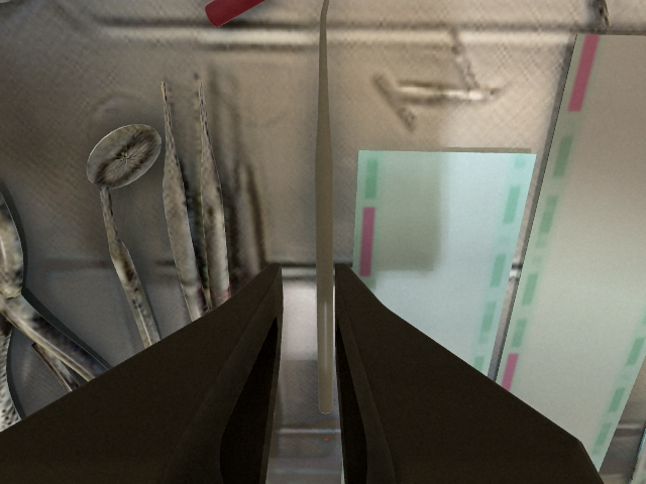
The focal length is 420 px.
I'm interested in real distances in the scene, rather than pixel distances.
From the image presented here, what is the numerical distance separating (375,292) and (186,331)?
79 millimetres

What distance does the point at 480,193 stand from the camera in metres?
0.122

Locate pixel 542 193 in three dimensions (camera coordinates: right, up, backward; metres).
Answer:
(0.063, 0.014, -0.122)

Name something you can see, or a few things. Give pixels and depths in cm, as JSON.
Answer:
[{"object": "beige dental probe", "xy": [327, 165], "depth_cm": 11.6}, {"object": "slender metal instrument", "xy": [209, 175], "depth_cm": 11.7}]

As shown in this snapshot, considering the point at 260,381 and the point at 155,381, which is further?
the point at 260,381

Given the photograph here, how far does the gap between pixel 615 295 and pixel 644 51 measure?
2.87 inches

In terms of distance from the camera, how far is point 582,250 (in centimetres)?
13.0

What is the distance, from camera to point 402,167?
0.391 ft

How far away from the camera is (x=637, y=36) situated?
0.347 ft

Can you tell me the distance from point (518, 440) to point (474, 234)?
93 mm

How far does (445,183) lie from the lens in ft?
0.397

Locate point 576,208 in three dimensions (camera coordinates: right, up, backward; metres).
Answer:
(0.075, 0.010, -0.124)

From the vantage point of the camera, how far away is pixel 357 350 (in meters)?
0.062

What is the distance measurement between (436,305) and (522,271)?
28mm

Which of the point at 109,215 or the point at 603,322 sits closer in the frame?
the point at 109,215

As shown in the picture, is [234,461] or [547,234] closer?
[234,461]

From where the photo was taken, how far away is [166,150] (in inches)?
4.59

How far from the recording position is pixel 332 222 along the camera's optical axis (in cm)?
12.4
